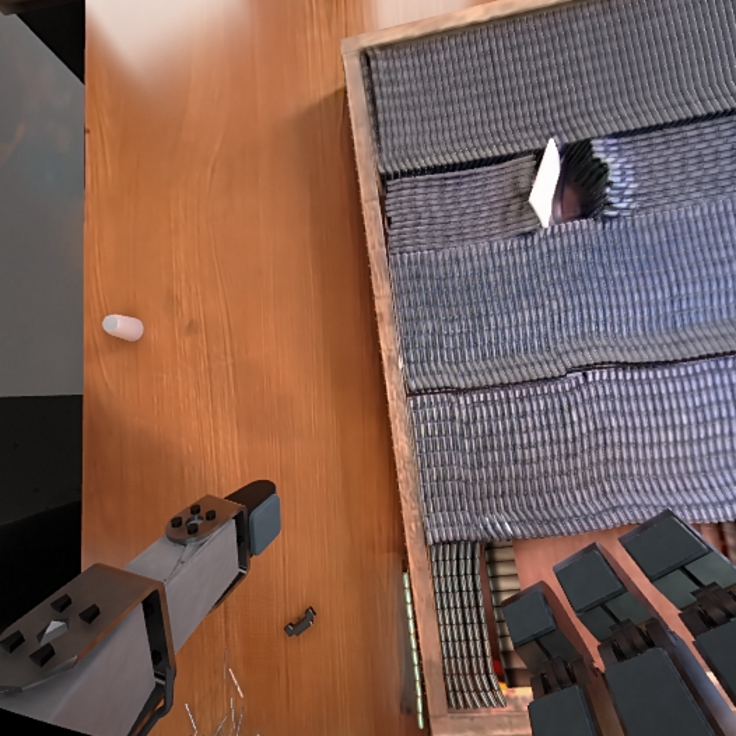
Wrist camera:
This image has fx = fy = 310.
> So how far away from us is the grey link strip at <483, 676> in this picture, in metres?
It's roughly 0.158 m from the lens.
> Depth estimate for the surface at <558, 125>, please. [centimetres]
Roughly 18.8 cm.
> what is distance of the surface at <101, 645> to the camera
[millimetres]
That's 70 mm.
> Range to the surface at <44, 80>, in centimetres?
117.1 cm.
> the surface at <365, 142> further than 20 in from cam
No.
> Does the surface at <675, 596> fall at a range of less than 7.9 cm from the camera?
No.
